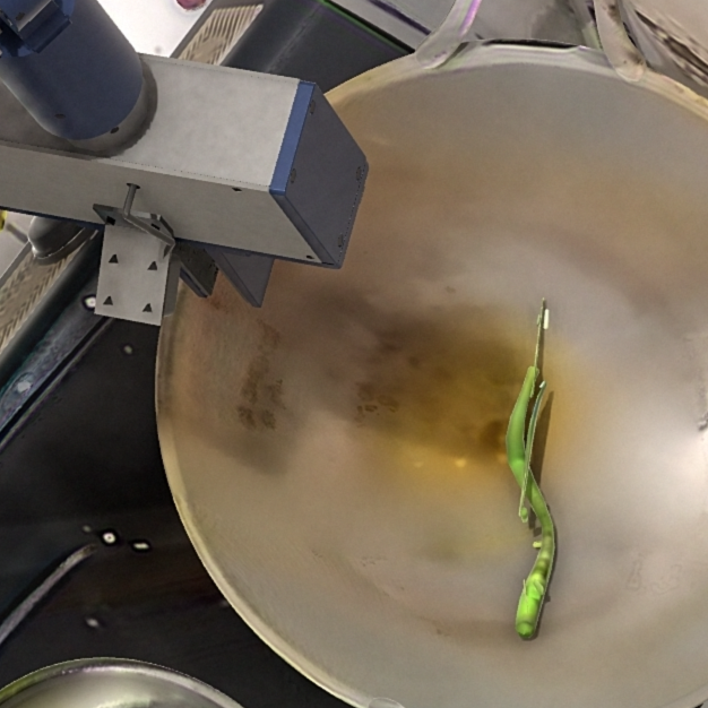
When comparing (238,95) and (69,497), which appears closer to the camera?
(238,95)

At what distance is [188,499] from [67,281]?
17.3 cm

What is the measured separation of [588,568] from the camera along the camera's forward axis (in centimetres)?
182.1

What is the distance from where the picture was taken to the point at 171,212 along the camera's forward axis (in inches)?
62.50

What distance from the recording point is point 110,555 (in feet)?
6.034

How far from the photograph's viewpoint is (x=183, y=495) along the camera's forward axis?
1.749 meters

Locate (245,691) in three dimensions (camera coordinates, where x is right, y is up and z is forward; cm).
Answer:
(-4.6, -14.3, 182.7)

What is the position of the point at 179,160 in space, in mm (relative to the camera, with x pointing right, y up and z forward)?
(-63, 69, 1543)

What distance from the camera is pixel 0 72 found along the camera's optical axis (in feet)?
4.857

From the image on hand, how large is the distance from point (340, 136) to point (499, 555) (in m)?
0.308

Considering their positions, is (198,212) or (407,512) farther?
(407,512)

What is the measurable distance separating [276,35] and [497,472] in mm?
229

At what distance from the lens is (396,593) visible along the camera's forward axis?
180.3cm

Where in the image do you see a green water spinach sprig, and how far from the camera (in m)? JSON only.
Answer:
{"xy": [516, 460], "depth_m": 1.834}

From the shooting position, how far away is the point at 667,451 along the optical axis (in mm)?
1836

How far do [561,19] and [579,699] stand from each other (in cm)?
30.6

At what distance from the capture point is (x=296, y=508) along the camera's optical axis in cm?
180.3
